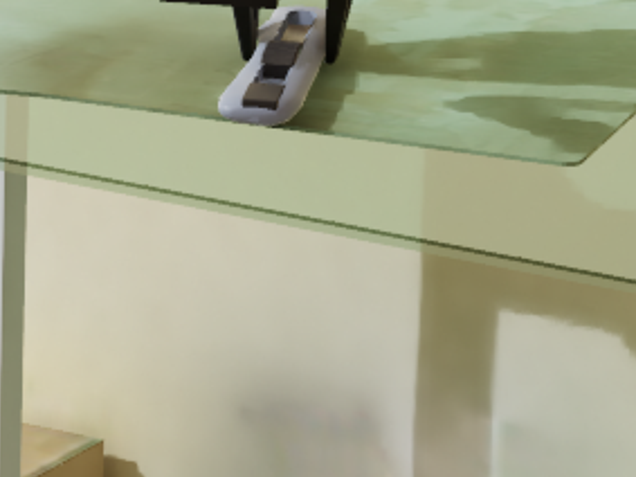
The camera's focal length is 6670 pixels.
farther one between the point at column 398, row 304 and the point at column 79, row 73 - The point at column 398, row 304.
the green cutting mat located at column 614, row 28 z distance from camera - 8.6 ft.
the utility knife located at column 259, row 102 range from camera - 8.1 ft.
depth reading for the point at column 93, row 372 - 10.7 ft.
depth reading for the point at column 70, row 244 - 10.7 ft.
